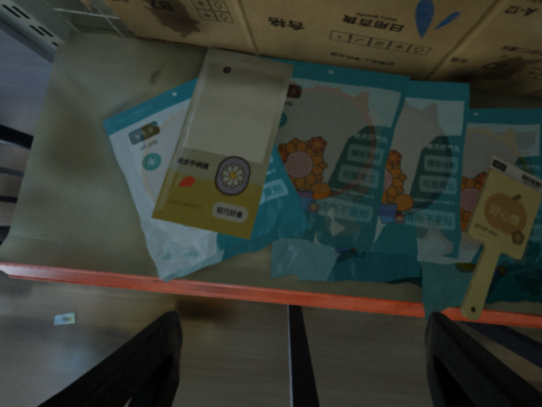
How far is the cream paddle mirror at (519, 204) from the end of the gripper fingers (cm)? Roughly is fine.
38 centimetres.
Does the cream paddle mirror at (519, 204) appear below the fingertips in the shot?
No.
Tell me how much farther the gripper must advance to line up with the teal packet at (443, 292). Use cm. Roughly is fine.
19 centimetres.
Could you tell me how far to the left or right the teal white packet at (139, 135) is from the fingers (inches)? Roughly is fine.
Left by 8 inches.
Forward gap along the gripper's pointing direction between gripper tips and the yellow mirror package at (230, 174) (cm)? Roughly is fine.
24 centimetres.
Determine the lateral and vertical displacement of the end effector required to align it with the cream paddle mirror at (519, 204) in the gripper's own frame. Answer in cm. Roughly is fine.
Right by 27 centimetres and down by 9 centimetres.
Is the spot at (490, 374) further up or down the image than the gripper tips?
Down.
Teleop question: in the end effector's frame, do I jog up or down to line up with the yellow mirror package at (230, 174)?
Down.
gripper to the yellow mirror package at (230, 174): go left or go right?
Left.
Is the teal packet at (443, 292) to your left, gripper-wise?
No.
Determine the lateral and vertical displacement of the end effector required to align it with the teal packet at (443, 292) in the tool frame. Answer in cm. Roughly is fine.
Right by 17 centimetres and down by 18 centimetres.
